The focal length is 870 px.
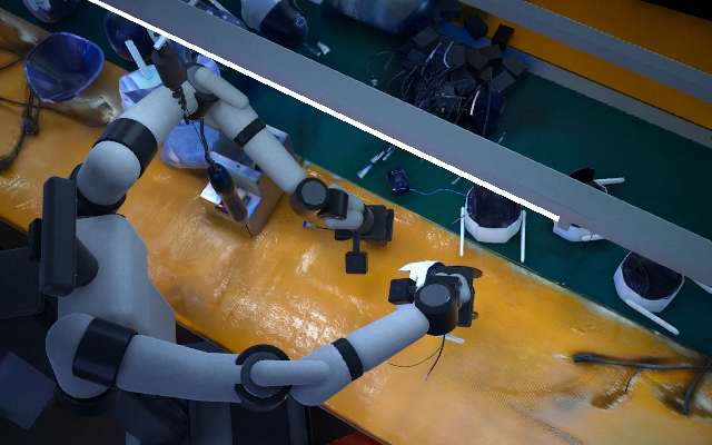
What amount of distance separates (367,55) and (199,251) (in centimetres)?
62.9

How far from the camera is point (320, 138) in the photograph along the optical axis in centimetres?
200.3

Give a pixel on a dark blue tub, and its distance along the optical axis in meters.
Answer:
(69, 60), 2.124 meters

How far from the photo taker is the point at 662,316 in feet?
5.765

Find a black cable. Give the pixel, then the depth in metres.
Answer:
(30, 129), 2.044 metres

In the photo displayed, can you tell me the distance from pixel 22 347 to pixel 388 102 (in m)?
0.804

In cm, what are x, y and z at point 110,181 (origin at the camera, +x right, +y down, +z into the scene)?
(-37.7, -6.2, 133.6)

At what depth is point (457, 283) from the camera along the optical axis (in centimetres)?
135.6

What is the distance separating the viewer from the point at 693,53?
2.020 metres

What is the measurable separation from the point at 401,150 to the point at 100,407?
93.0 centimetres

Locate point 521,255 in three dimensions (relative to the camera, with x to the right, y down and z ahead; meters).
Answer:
(0.343, 0.068, 1.802)

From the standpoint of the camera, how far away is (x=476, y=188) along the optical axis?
1.757 m

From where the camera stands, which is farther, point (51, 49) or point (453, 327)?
point (51, 49)

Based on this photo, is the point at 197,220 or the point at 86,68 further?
the point at 86,68

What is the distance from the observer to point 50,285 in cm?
117.4

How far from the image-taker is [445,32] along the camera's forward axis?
6.897ft

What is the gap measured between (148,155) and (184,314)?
0.543 m

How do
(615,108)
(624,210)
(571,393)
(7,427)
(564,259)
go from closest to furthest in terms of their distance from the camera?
(624,210) < (571,393) < (564,259) < (615,108) < (7,427)

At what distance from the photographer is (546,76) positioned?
2026 millimetres
